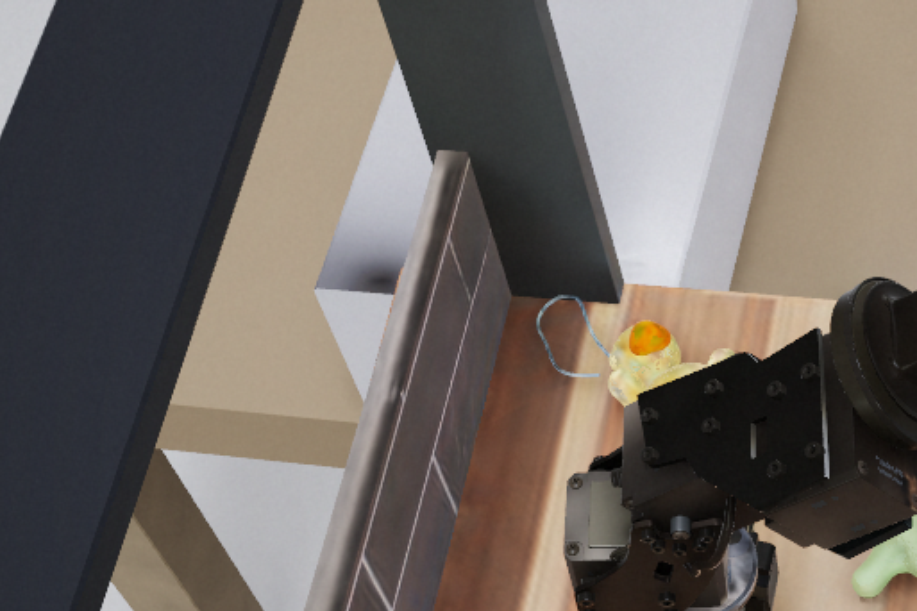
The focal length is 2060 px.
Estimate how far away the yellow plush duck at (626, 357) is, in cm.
79.8
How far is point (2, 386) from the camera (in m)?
0.44
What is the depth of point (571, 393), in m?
0.84
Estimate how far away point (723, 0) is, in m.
0.96
